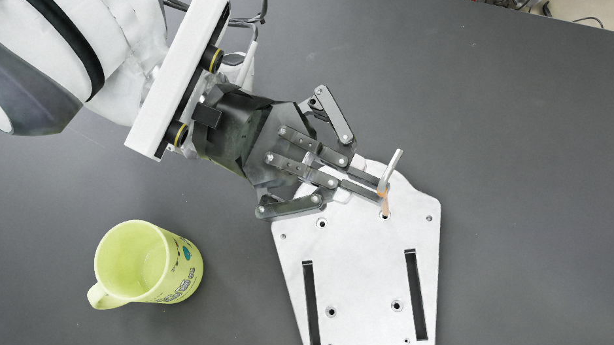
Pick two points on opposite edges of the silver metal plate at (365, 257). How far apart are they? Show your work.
Physical size ≈ 15.4 cm
Edge pixels: (296, 321), (437, 286)
Size in pixels = √((437 - 296)² + (321 - 286)²) = 145 px
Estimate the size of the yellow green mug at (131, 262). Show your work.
Physical size ≈ 12.1 cm
Edge pixels: (94, 266), (201, 257)
Size in pixels = √((201 - 94)² + (266 - 257)²) = 107 px
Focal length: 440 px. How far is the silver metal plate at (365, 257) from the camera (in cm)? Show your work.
Depth = focal length · physical size / size in pixels = 440 · 15.4 / 145 = 46.7 cm
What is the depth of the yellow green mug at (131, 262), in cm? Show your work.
Depth = focal length · physical size / size in pixels = 440 · 12.1 / 107 = 49.8 cm
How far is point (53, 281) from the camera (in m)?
0.58
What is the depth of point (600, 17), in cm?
123.7
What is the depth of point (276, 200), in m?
0.38
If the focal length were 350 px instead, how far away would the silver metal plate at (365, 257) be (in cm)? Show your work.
Depth = focal length · physical size / size in pixels = 350 · 15.4 / 145 = 37.2 cm
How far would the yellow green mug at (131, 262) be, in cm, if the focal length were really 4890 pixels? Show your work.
Depth = focal length · physical size / size in pixels = 4890 · 12.1 / 107 = 553.0 cm
